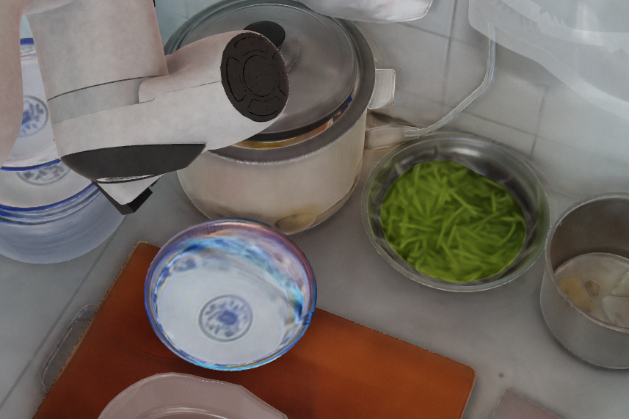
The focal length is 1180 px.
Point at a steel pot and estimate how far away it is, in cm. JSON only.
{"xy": [587, 234], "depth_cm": 126.9}
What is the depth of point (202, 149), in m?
0.914
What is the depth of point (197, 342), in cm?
120.7
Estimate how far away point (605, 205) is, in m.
1.230
